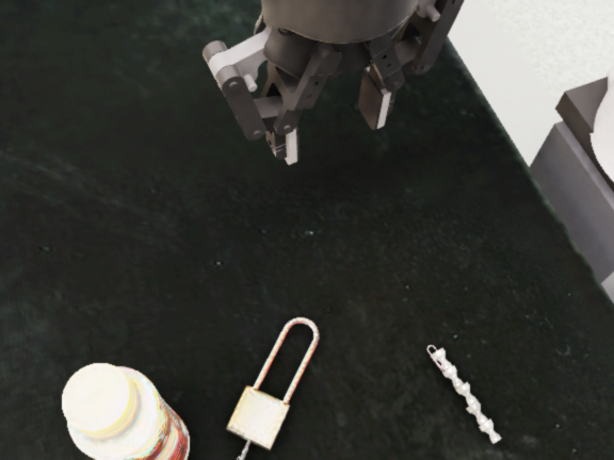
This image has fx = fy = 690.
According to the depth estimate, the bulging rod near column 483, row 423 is 20.7 inches from the camera.
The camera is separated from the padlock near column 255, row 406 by 20.6 inches.
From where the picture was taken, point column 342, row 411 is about 21.1 inches away.
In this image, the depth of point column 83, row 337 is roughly 22.0 inches.
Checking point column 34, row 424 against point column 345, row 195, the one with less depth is point column 34, row 424.
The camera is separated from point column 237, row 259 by 23.3 inches.
